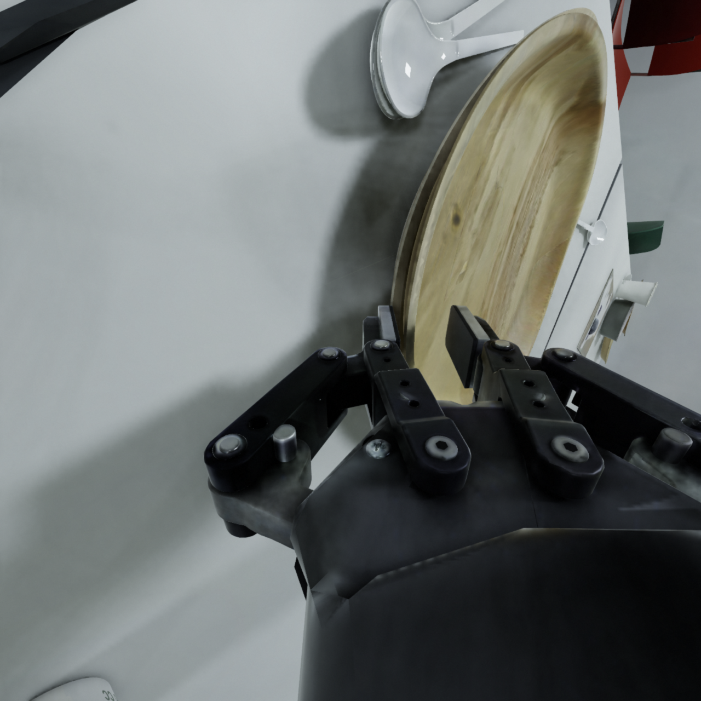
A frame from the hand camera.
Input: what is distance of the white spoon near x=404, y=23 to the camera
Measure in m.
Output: The camera is 0.136 m from the white spoon near x=404, y=23.
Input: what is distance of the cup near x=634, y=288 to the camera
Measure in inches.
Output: I'd estimate 43.1 in.
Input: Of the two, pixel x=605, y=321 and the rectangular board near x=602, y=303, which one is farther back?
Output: That's pixel x=605, y=321.
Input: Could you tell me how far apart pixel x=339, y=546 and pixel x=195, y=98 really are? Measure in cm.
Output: Around 11.9 cm, point to point.
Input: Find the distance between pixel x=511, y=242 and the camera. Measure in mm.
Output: Somewhere near 262 mm.
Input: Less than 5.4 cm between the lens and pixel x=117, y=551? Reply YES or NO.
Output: NO
